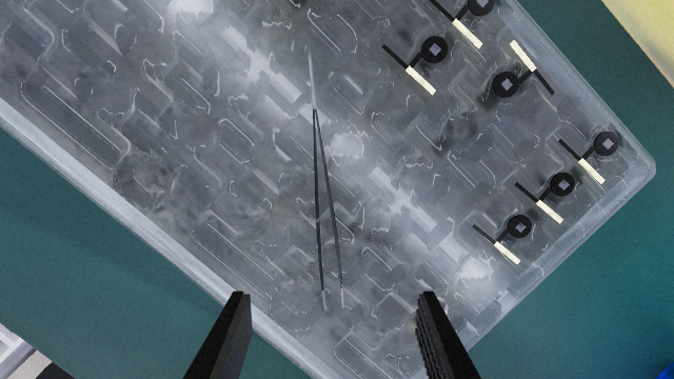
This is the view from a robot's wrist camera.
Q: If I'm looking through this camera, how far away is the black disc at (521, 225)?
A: 24.1 cm.
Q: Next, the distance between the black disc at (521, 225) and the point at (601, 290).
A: 7.4 cm.
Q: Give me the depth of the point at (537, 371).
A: 27.0 cm.
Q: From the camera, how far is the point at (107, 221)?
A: 23.5 cm.
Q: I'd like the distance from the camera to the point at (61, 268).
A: 23.9 cm.
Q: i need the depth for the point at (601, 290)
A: 26.1 cm.
